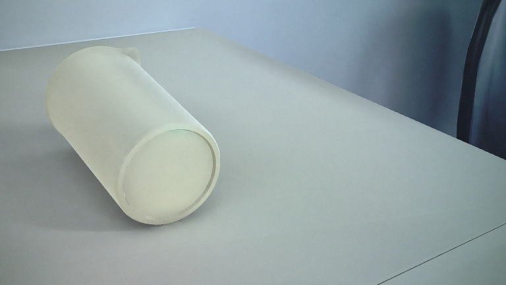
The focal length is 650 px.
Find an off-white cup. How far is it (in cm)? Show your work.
Position in the image: (128, 116)
Endpoints: (89, 168), (173, 98)
Size in the image = sqrt((173 - 89)**2 + (168 - 98)**2) = 109 px
Actual size ~ 5.6 cm
Distance = focal length * actual size / size in the image = 650 * 5.6 / 109 = 33.4 cm
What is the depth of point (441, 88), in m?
1.041
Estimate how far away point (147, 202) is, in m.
0.323
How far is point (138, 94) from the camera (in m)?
0.335
